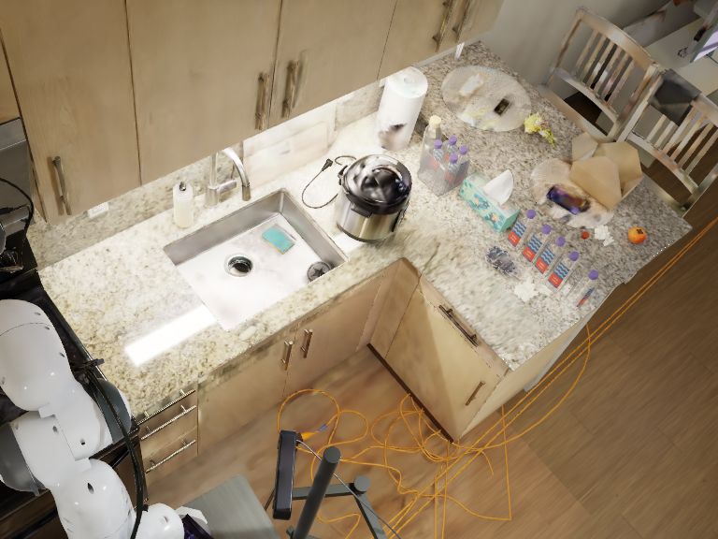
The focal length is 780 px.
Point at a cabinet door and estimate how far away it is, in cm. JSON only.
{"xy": [260, 391], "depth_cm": 295.2}
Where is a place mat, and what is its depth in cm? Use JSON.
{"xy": [453, 111], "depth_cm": 308.0}
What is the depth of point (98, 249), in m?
2.595
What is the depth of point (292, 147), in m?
2.857
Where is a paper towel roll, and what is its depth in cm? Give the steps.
Location: (388, 128)
Edge pixels: (380, 102), (418, 114)
Size in pixels = √((418 - 380)² + (114 - 102)²) = 40 px
Real size ≈ 15.2 cm
Depth = focal length · real size / size in pixels = 780 · 15.2 / 40 = 296.4 cm
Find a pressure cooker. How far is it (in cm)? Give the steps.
Location: (380, 184)
Edge pixels: (371, 242), (374, 154)
Size in pixels = √((374 - 371)² + (242 - 154)²) = 88 px
Real size ≈ 30.8 cm
Depth = focal length · real size / size in pixels = 780 · 30.8 / 88 = 273.0 cm
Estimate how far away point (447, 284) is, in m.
2.761
